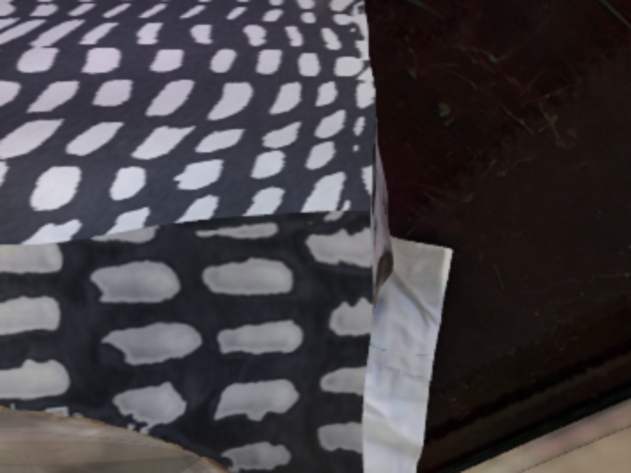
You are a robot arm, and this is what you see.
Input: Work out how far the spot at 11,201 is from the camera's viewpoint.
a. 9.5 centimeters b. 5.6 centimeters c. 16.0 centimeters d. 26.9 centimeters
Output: a
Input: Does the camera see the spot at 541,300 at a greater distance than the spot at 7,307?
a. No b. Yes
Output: b
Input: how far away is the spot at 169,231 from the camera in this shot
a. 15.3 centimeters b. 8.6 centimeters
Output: b
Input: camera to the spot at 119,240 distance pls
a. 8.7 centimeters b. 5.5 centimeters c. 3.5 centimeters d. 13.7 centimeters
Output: a
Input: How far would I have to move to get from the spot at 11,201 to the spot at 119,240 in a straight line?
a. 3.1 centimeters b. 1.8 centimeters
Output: b
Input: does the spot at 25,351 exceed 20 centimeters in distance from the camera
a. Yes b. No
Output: b
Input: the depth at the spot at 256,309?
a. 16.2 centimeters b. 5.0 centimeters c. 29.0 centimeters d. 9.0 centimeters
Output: d
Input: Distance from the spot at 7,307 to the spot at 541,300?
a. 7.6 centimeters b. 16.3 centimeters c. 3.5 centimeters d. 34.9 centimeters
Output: d
